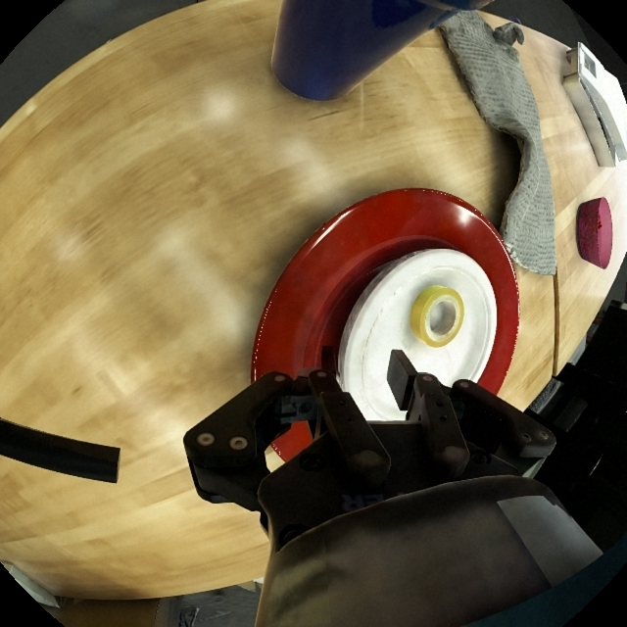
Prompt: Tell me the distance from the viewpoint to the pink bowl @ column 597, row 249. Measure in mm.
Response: 243 millimeters

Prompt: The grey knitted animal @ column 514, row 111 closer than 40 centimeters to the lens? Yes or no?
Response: Yes

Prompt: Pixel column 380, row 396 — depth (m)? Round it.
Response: 0.20 meters

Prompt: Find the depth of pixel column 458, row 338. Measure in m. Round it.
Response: 0.21 meters

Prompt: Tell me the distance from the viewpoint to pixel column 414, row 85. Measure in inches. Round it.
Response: 7 inches

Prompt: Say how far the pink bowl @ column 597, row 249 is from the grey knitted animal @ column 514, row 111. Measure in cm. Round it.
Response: 24 centimeters

